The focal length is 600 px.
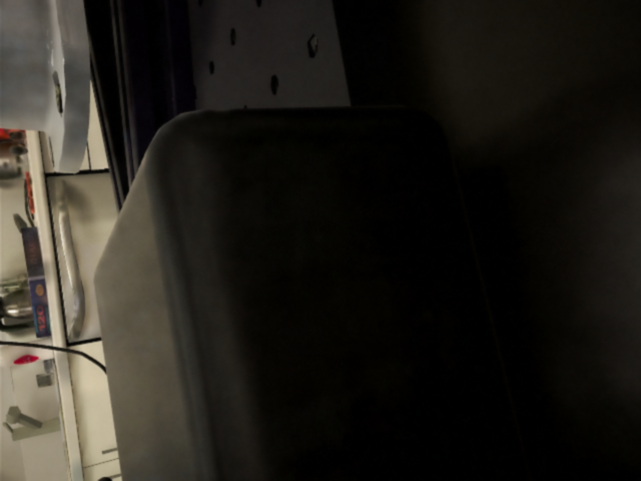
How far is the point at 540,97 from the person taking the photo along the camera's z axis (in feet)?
0.327

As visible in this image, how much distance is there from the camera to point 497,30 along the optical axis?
106 mm

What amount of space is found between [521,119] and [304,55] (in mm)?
63

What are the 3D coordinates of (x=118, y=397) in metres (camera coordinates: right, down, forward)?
(-0.049, 0.038, 0.146)

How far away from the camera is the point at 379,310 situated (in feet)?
0.272

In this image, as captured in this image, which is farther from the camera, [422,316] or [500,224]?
[500,224]

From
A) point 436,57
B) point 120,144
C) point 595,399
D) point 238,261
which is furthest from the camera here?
point 120,144

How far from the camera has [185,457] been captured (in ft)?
0.267

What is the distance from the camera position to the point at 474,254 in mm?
94

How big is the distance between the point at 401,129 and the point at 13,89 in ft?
0.630

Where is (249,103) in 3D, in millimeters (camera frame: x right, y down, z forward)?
(-22, -42, 184)

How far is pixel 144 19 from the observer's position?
22.1 cm

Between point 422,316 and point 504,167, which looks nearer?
point 422,316

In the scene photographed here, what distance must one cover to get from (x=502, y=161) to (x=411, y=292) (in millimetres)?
38

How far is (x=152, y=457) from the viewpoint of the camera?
10.8 centimetres

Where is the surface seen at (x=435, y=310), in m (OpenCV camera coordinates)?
(0.017, 0.010, 0.087)

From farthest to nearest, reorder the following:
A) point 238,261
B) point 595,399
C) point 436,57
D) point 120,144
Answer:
point 120,144 → point 436,57 → point 595,399 → point 238,261

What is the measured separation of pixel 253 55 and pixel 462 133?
3.24 inches

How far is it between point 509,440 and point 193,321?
0.049 meters

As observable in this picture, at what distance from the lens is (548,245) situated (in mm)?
102

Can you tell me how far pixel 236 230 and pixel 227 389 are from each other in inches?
0.77

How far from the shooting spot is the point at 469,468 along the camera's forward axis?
83mm

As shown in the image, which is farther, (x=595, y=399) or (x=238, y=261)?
(x=595, y=399)
